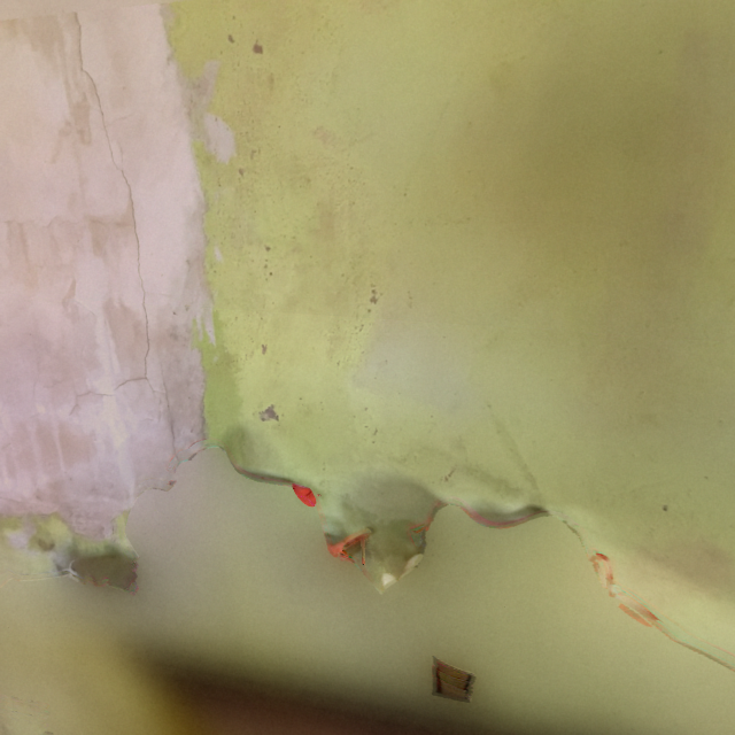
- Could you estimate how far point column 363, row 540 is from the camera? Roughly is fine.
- 44 cm
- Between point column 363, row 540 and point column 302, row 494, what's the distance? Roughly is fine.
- 7 cm
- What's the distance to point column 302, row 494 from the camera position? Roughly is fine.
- 45 cm
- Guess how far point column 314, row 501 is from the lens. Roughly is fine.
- 45 cm
